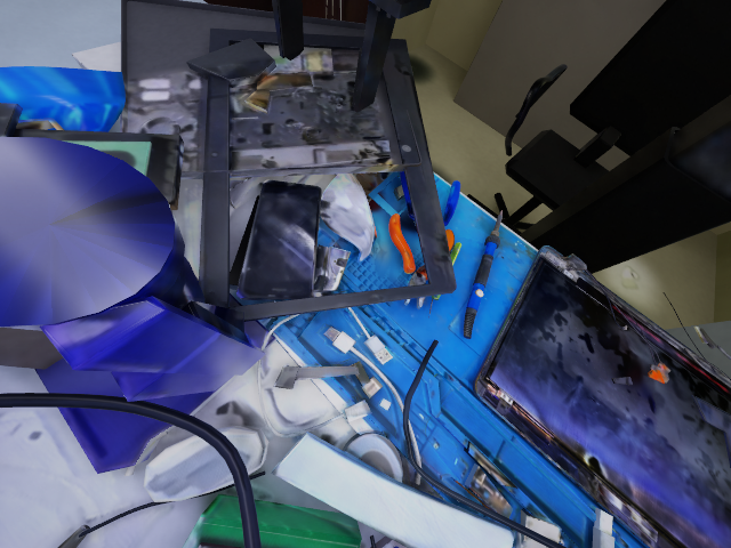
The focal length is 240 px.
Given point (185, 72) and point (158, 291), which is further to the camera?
point (185, 72)

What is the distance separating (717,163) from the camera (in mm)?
334

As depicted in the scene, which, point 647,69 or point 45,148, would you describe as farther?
point 647,69

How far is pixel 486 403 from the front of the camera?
0.231m

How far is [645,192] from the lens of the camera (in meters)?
0.393

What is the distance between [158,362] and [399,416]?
0.650ft

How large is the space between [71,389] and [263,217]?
194 mm

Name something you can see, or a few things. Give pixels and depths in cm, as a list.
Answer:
- black smartphone (286,206): 25.6 cm
- long white bar (353,476): 17.6 cm
- black laptop screen panel (656,481): 23.1 cm
- crumpled white wrapper (346,190): 28.7 cm

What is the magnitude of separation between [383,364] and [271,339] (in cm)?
11.0

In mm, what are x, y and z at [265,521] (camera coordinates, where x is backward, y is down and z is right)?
(-160, 166, -67)

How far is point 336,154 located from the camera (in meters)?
0.259

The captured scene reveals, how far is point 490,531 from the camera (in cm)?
17.8

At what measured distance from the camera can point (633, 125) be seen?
910 millimetres

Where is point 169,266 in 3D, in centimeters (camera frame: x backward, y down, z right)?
(-7.9, -0.2, -6.5)

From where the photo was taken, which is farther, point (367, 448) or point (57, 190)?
point (367, 448)

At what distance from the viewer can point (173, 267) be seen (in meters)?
0.082

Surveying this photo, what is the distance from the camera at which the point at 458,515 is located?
7.02 inches

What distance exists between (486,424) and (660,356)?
254 millimetres
